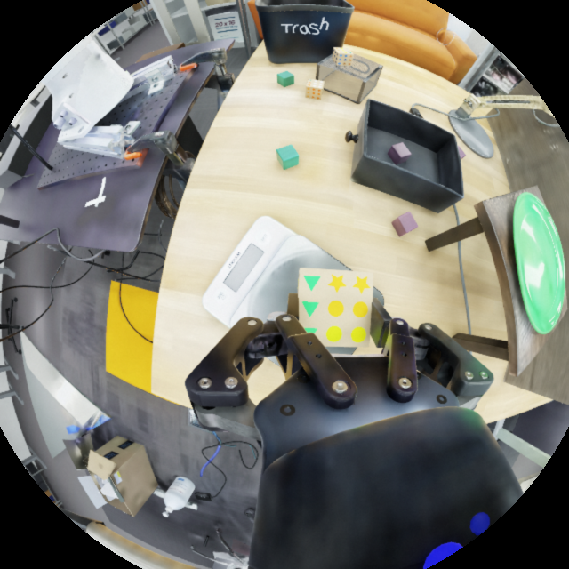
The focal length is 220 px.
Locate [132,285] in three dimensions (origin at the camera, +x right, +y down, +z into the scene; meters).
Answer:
(-0.870, 0.008, 1.041)

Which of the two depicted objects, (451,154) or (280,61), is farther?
(280,61)

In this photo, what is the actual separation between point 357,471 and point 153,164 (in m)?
0.40

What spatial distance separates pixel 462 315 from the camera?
0.28m

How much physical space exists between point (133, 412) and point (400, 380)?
1.57 meters

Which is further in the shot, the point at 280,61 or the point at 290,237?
the point at 280,61

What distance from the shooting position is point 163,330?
0.29 m

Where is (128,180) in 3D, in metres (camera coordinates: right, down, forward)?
(-0.257, -0.172, 0.268)

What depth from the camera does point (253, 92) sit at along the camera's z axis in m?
0.32

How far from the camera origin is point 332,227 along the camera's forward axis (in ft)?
0.96

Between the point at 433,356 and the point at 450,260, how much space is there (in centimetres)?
26.5

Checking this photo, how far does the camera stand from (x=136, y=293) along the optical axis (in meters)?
1.04

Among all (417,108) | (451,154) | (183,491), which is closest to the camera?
(451,154)

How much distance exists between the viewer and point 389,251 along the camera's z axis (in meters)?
0.29

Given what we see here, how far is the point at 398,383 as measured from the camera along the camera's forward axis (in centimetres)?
6.7

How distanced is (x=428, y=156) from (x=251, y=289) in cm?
37.9

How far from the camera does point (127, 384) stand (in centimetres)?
100.8
